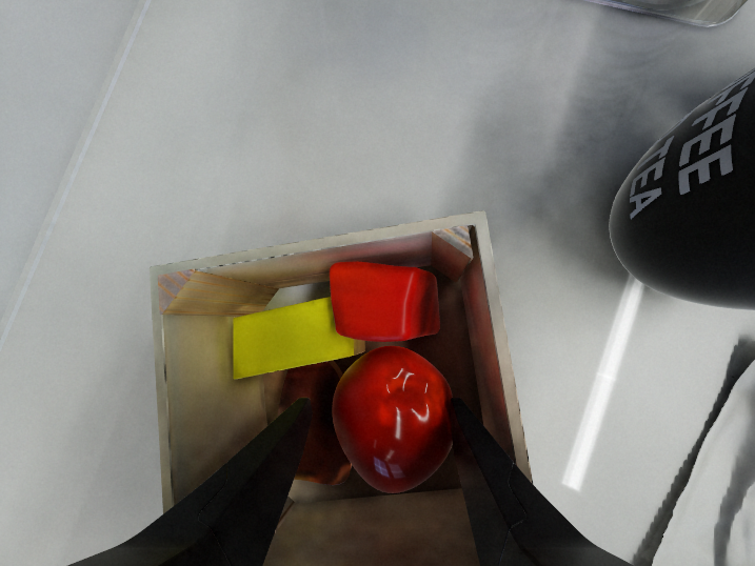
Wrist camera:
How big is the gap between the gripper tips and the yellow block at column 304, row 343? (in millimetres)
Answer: 47 mm
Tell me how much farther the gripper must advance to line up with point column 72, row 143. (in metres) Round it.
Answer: 0.13 m
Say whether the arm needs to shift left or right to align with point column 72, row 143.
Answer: left
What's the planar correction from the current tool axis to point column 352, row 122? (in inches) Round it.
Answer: 1 in left and 5 in up
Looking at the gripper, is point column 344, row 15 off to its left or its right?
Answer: left
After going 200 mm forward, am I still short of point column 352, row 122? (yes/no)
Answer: no
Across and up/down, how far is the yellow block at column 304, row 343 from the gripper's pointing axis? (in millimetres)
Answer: 37 mm left and 17 mm up
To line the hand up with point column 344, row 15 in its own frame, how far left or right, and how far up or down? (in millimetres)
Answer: 29 mm left and 188 mm up
